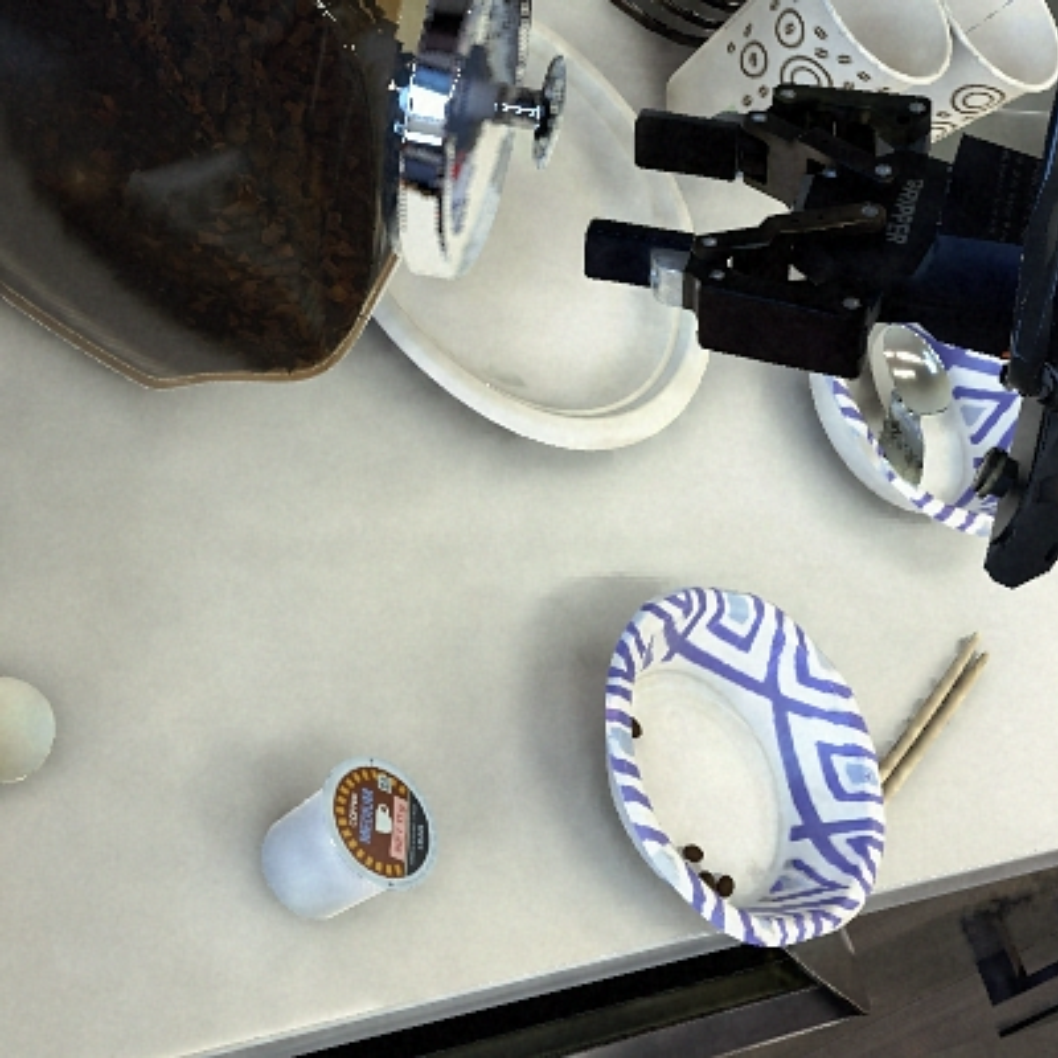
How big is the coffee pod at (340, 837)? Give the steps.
Real span ≈ 6.2 cm
Edge pixels: (262, 866), (430, 804)
Apparent span = √((430 − 262)² + (866 − 804)²) = 179 px
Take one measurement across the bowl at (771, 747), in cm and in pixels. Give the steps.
Real span ≈ 14.8 cm
Edge pixels: (696, 587), (786, 943)
Apparent span = √((786 − 696)² + (943 − 587)²) = 367 px
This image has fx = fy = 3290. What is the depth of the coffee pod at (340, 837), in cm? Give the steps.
Depth = focal length × real span ÷ apparent span = 3290 × 6.2 ÷ 179 = 114.0 cm
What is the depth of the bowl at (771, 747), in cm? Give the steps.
Depth = focal length × real span ÷ apparent span = 3290 × 14.8 ÷ 367 = 132.7 cm
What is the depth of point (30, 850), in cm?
108.1
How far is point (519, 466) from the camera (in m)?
1.342
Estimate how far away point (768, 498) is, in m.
1.453
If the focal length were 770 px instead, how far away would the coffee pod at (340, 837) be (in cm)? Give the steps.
Depth = focal length × real span ÷ apparent span = 770 × 6.2 ÷ 179 = 26.7 cm
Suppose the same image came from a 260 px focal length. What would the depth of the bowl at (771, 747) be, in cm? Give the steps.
Depth = focal length × real span ÷ apparent span = 260 × 14.8 ÷ 367 = 10.5 cm
